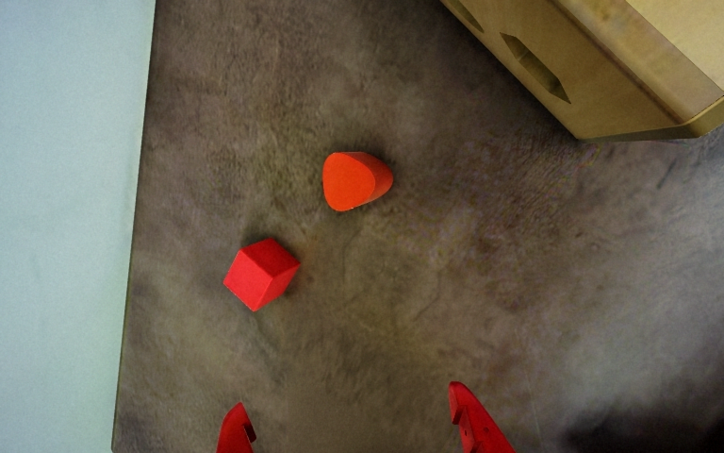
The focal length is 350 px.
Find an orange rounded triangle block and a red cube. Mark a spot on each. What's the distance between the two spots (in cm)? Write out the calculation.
Orange rounded triangle block: at (350, 192), depth ≈ 22.0 cm
Red cube: at (262, 282), depth ≈ 26.0 cm
Offset in the image plane ≈ 9.3 cm
Depth offset = 26.0 - 22.0 = 4.0 cm
Distance = √(offset in the image plane² + depth offset²) = √(9.3² + 4.0²) = 10.1 cm
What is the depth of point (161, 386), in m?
0.409
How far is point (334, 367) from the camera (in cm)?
29.9
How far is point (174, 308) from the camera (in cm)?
36.9
